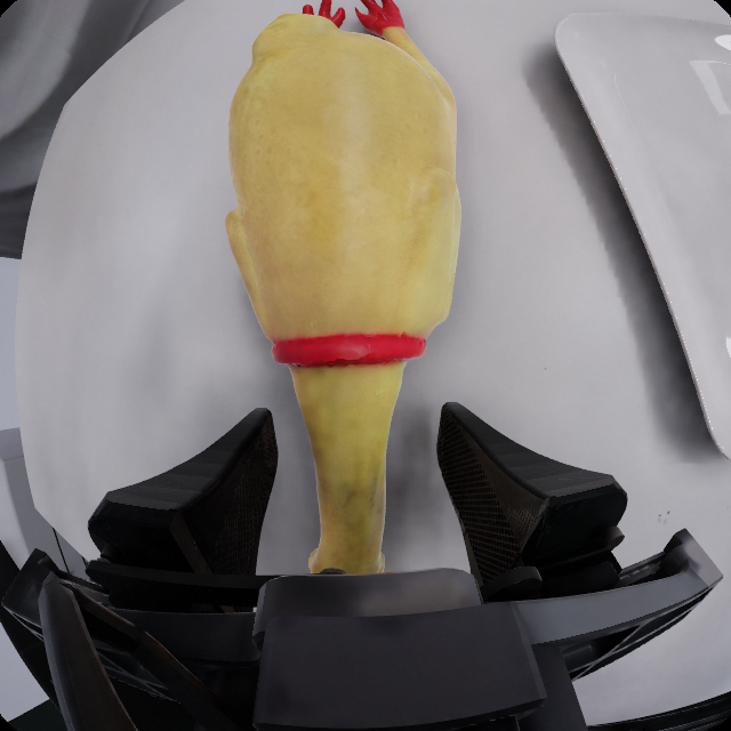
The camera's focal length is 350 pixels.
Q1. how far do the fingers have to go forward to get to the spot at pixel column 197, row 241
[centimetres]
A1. around 10 centimetres

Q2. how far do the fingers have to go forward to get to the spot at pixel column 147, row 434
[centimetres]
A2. around 7 centimetres

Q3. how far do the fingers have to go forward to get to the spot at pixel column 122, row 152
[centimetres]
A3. around 19 centimetres

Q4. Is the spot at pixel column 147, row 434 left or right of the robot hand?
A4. left

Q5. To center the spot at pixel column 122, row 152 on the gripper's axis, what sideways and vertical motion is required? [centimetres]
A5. left: 21 centimetres, then up: 16 centimetres

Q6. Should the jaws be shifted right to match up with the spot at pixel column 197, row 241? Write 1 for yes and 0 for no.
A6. 0

